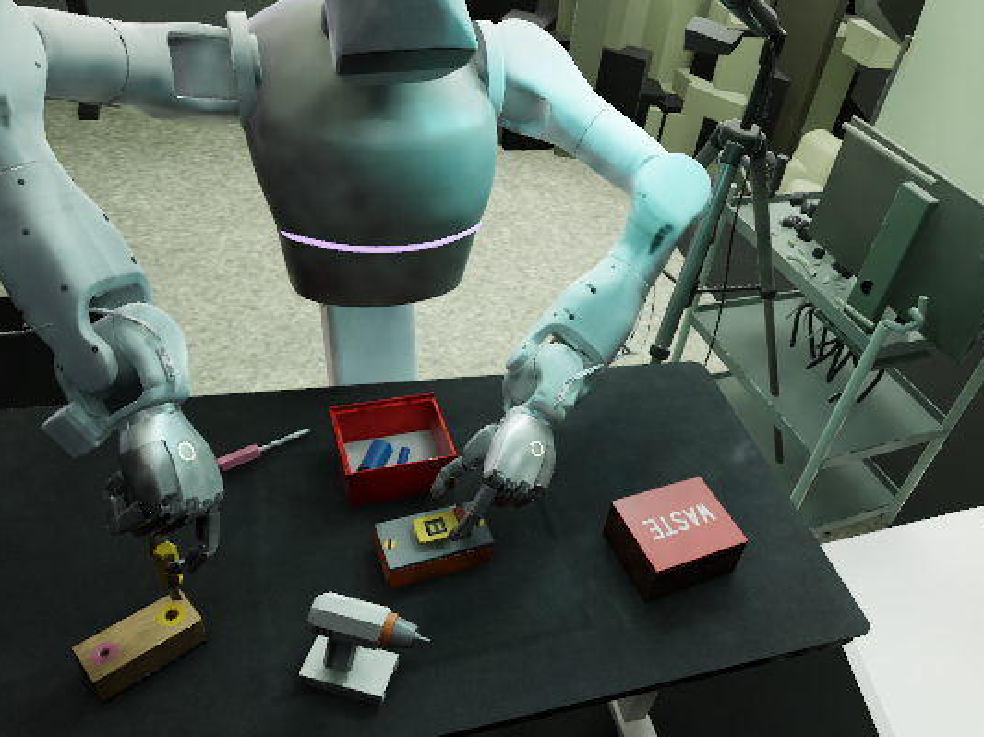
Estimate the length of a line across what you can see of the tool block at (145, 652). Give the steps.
Physical size: about 7.0 cm
Edge pixels: (125, 618), (157, 672)
Size in the image = sqrt((157 - 125)^2 + (672 - 618)^2) = 63 px
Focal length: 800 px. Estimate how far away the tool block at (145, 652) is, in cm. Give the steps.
Distance = focal length * physical size / size in the image = 800 * 7.0 / 63 = 88.9 cm
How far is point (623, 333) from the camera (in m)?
1.101
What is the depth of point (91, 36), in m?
0.853
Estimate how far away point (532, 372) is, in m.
1.057
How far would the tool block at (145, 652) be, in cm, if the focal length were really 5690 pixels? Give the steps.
Distance = focal length * physical size / size in the image = 5690 * 7.0 / 63 = 632.2 cm
